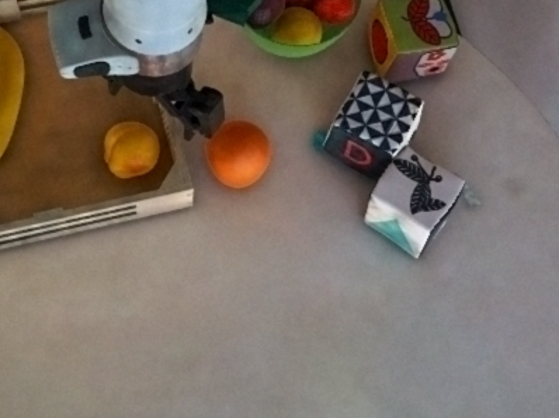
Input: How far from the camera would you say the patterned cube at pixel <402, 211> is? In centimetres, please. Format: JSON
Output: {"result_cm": 111.8}
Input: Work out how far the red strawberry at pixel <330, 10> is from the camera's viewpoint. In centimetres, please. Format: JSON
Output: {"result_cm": 118.4}
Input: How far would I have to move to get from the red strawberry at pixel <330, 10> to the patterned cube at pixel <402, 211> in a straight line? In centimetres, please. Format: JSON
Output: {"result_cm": 24.8}
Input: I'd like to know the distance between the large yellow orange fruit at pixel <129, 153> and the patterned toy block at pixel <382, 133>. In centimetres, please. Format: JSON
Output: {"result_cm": 27.3}
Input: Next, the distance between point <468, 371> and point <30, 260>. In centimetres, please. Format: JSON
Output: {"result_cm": 49.0}
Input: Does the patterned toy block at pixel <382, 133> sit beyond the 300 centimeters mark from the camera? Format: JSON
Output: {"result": false}
